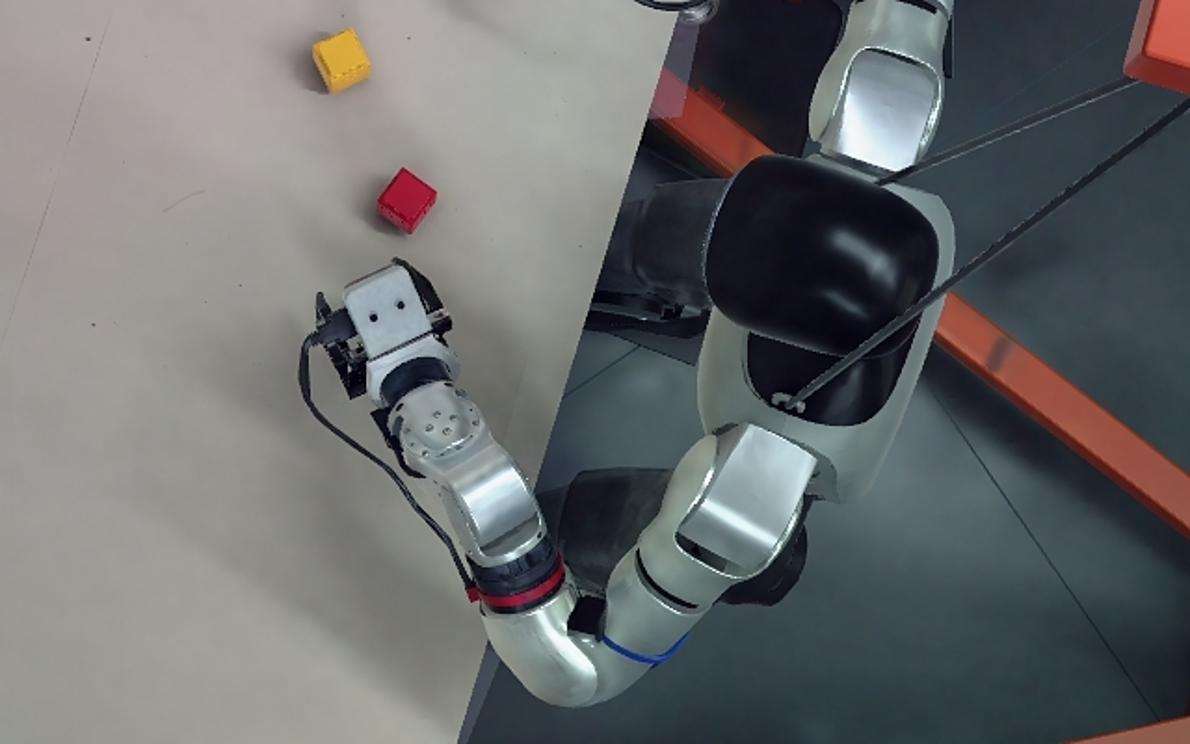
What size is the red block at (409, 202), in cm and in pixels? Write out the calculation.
Physical span ≈ 3.5 cm
Opposite edges: (386, 186), (425, 214)
Apparent span = √((425 - 386)² + (214 - 186)²) = 48 px
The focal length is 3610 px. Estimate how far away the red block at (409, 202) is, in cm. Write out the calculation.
Distance from the camera = focal length × physical span / apparent span = 3610 × 3.5 / 48 = 263.2 cm
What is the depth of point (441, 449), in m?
2.451
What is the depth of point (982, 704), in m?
3.448
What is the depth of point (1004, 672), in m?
3.454
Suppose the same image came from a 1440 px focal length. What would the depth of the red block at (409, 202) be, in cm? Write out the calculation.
Distance from the camera = focal length × physical span / apparent span = 1440 × 3.5 / 48 = 105.0 cm
